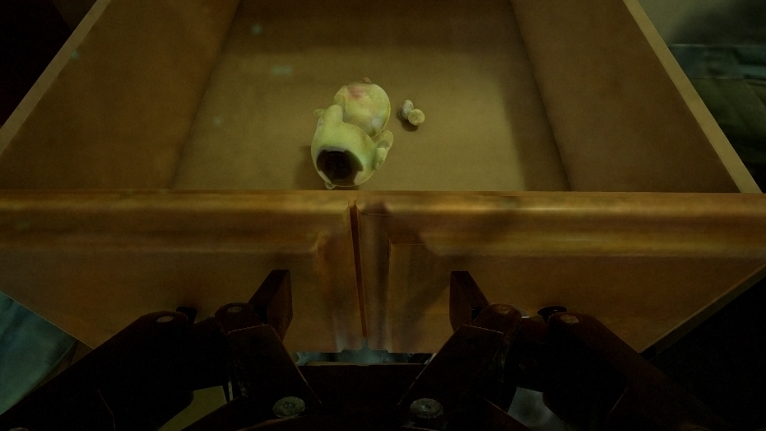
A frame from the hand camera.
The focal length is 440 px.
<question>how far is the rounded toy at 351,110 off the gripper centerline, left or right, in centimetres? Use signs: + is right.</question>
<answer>-1.6</answer>
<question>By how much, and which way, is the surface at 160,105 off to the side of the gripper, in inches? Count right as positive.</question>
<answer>-6.2</answer>
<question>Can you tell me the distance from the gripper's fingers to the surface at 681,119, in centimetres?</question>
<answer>16.9</answer>
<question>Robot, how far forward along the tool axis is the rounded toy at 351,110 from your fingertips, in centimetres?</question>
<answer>12.5</answer>
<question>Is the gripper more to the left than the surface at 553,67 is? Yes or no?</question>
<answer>Yes.</answer>
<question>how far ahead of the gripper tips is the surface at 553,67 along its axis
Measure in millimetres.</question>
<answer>215</answer>
